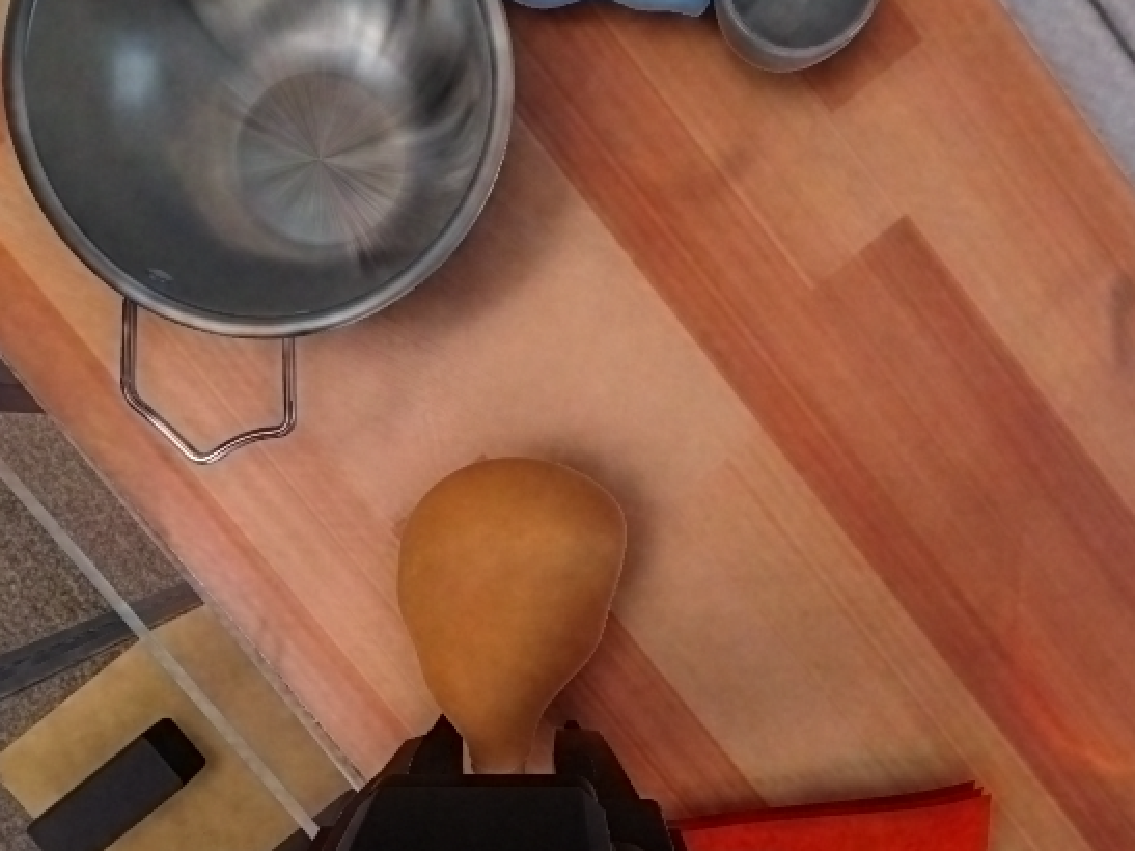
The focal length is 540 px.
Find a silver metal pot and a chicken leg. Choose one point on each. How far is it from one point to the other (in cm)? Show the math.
Silver metal pot: at (301, 15), depth ≈ 12.8 cm
Chicken leg: at (511, 596), depth ≈ 10.0 cm
Difference in the image plane ≈ 14.0 cm
Depth difference = 12.8 - 10.0 = 2.8 cm
Distance = √(difference in the image plane² + depth difference²) = √(14.0² + 2.8²) = 14.3 cm
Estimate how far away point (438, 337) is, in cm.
13.6
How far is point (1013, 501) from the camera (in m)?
0.138
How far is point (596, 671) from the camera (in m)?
0.140
